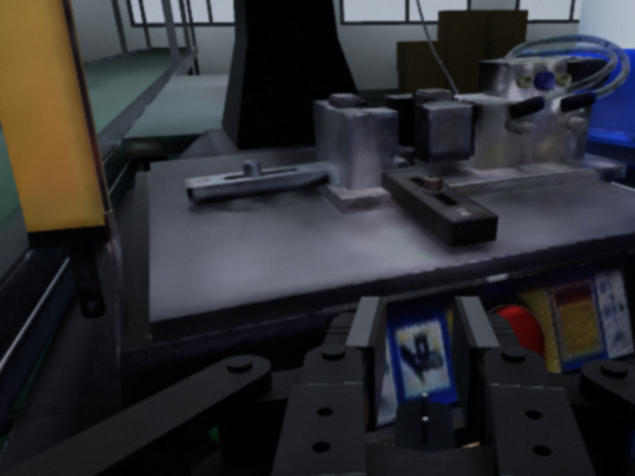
1. Give me the range from the camera to the air hose at 589,49. Give it in cm. Reply in plain English.
It's roughly 49.1 cm from the lens.
2. Which is nearest the camera out of the dark metal bar at 479,226 and the surface at 313,190? Reply in plain English.
The dark metal bar at 479,226 is closer to the camera.
3. How big is the depth gap between the metal fixture block at 345,135 and the surface at 507,383 in cm? Reply in plain English.
Approximately 29.1 cm.
4. The dark metal bar at 479,226 to the metal fixture block at 345,135, how far in cm? Reply in plain English.
13.2 cm or so.
5. As seen in the photo, which lies farther from the camera: the surface at 391,310 or the surface at 313,19? Reply in plain English.
The more distant is the surface at 313,19.
6. Measure the straight-line distance from the air hose at 589,49 to the surface at 23,193. Give it in cm. Reply in plain English.
About 48.0 cm.
7. How far does the surface at 507,383 sit from the surface at 391,310 in cm? Reply in plain English.
roughly 17.7 cm
8. Tell me how far into the scene the surface at 147,396 sits, measured from the camera. Give it in cm. Reply in plain English.
The surface at 147,396 sits about 25.1 cm away.
